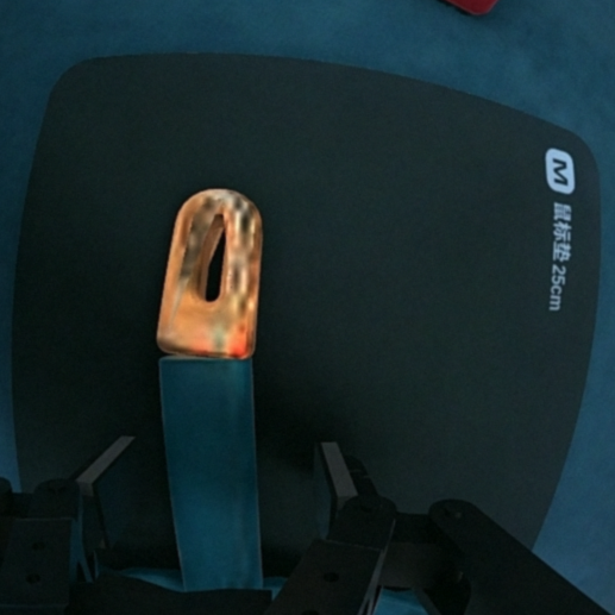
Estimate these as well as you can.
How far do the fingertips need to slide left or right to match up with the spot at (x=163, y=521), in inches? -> Should be 1.1 inches to the left.
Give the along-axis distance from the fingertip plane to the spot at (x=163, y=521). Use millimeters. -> Around 13 millimeters forward.
